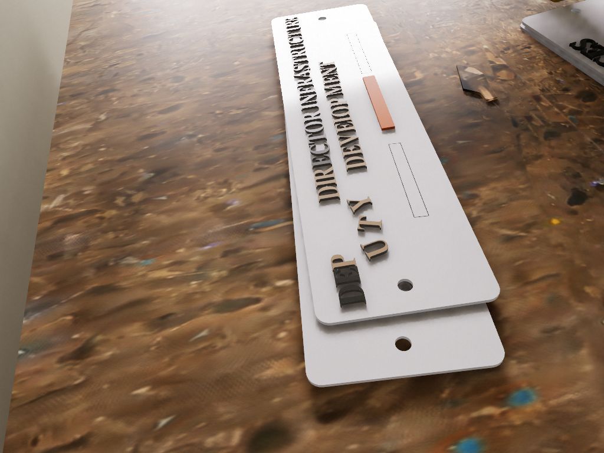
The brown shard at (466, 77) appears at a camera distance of 52.9 centimeters.
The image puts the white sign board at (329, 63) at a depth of 55.9 centimeters.
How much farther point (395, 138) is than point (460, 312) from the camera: 12.7 centimeters.
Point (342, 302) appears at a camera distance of 34.1 centimeters.
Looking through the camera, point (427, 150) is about 44.2 centimeters away.
